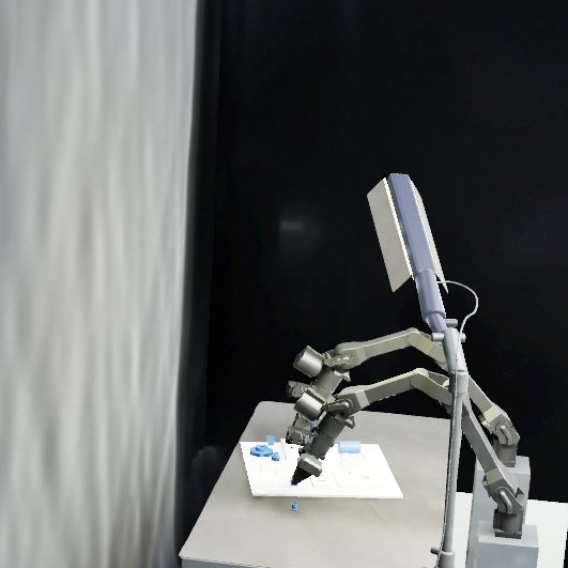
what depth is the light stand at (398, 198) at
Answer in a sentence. It's roughly 3.60 m from the lens.
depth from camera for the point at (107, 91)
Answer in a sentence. I'd say 3.89 m.
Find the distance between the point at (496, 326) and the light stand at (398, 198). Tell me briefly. Roughly 1.58 m in a straight line.
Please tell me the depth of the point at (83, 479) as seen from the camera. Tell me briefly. 3.98 m.
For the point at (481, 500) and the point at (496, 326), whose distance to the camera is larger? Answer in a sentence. The point at (496, 326), it's more distant.
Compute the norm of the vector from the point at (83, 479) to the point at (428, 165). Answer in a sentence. I'd say 1.67 m.
